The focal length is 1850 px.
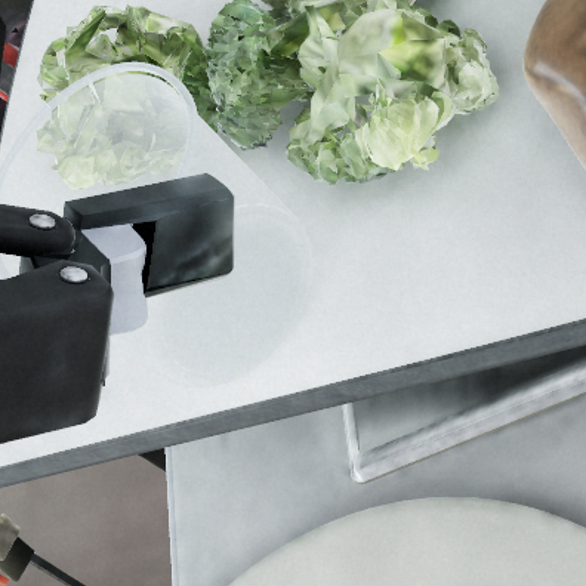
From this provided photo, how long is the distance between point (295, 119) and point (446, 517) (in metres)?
0.115

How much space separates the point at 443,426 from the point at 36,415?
0.719 ft

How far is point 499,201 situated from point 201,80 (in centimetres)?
10.1

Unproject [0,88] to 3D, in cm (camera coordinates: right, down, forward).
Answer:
(-15.1, -10.6, 94.7)

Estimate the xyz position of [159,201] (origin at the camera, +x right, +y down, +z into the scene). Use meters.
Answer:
(-0.025, -0.017, 0.349)

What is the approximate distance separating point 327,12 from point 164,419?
12.0 cm

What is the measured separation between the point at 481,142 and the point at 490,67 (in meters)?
0.024

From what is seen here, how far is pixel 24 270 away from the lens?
0.331 metres

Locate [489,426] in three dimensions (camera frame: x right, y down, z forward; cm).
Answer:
(5.4, 3.7, 51.2)

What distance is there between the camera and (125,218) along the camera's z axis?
34.5 centimetres

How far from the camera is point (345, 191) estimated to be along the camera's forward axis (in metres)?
0.505

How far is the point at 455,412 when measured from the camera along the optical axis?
51.6 cm

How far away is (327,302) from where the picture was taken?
491 mm

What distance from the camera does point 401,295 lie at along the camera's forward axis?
477mm

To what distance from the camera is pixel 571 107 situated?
42.5 cm

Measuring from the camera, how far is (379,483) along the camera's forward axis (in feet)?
1.729

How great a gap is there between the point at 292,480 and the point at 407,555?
0.061 metres

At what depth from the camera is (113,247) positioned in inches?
13.21
